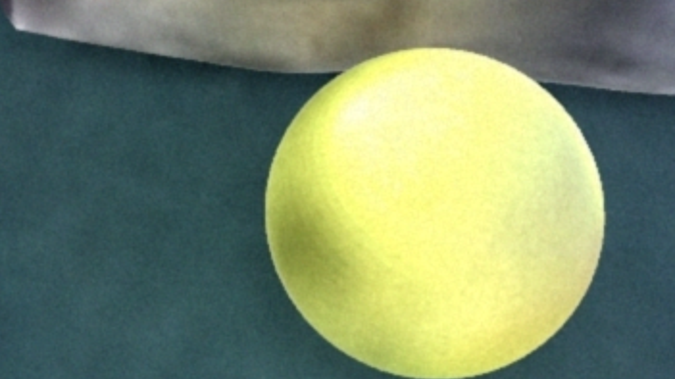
### Quick one: depth of the surface at 468,174?
Depth: 4.0 inches.

### Of the surface at 247,49 and the yellow ball seen at 445,156, which is a longer way from the camera?
It would be the surface at 247,49.

### Depth estimate for the surface at 347,139, please.
Roughly 4.3 inches from the viewpoint.

